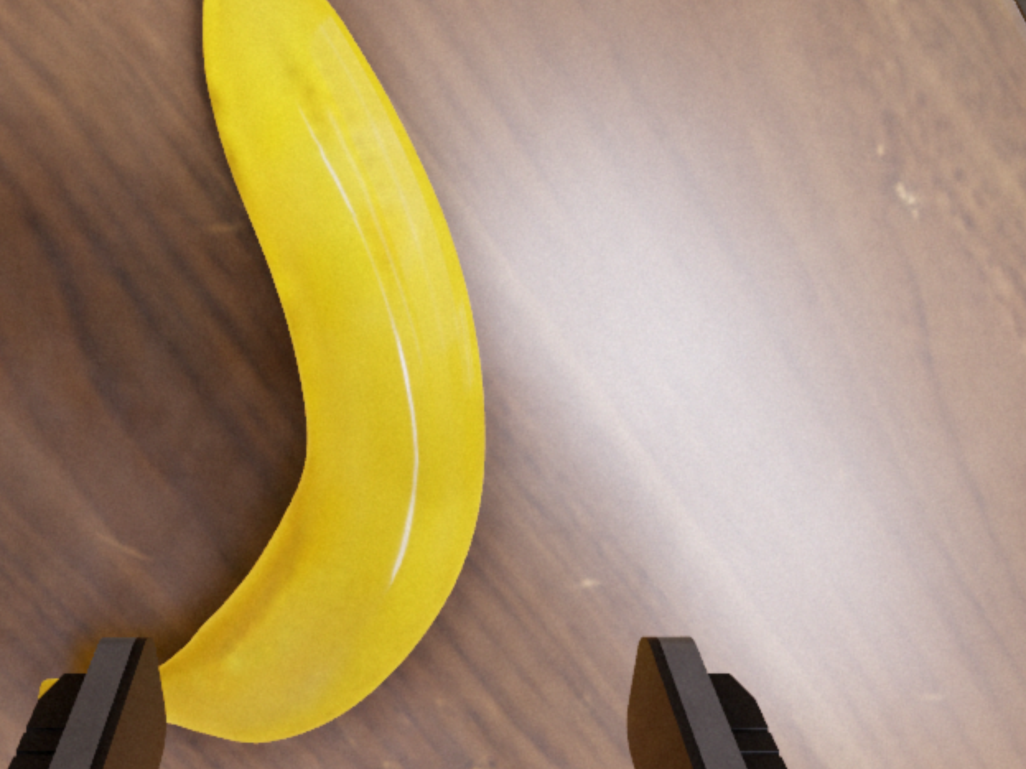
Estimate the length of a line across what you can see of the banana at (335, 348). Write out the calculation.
Physical size ~ 13.2 cm
Edge pixels: (311, 729), (355, 44)
Apparent size = sqrt((355 - 311)**2 + (729 - 44)**2) = 686 px
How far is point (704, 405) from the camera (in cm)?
21.4
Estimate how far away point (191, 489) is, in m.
0.218
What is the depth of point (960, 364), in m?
0.212
